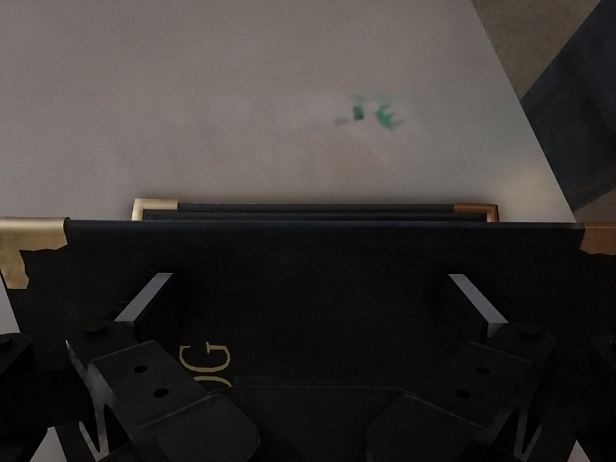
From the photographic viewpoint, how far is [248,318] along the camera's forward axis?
15.6cm

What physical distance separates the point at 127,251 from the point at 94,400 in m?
0.065

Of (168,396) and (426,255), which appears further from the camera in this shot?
(426,255)

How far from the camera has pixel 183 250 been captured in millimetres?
144

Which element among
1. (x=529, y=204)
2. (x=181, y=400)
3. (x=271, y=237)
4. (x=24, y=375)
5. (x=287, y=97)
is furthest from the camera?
(x=287, y=97)

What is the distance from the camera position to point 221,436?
6.1 cm

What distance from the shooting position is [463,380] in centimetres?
7.7

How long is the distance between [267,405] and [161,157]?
232 mm

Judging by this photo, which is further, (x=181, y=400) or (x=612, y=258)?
(x=612, y=258)

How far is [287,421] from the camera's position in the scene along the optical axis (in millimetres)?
76

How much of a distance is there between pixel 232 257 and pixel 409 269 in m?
0.058

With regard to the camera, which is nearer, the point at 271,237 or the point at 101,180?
the point at 271,237

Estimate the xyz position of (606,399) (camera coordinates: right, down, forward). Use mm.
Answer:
(64, 36, 96)

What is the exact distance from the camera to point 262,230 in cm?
14.1

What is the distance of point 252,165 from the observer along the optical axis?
281 millimetres

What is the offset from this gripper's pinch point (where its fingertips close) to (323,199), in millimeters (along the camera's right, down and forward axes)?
(9, -41, 118)

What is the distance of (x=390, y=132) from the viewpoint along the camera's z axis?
28.8 cm

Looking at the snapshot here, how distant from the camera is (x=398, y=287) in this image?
15.0 cm

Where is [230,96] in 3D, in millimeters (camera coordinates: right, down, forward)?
(-51, -89, 295)

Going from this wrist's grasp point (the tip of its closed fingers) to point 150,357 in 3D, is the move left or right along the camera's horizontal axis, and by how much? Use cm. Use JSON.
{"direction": "left", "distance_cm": 3.1}

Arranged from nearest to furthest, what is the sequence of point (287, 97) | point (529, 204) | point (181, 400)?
1. point (181, 400)
2. point (529, 204)
3. point (287, 97)

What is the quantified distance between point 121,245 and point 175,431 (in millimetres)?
94

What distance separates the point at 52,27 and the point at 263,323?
0.282m

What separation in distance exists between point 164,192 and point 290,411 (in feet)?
0.727

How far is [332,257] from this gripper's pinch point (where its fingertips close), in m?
0.019

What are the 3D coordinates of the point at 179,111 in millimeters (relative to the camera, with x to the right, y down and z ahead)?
(-84, -78, 291)

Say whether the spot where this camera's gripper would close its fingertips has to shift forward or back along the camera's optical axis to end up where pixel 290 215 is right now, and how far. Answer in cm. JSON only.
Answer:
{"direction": "forward", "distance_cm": 10.6}
